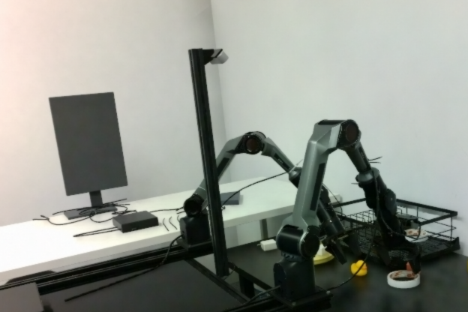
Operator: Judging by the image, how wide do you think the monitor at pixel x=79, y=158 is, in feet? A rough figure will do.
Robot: approximately 1 foot
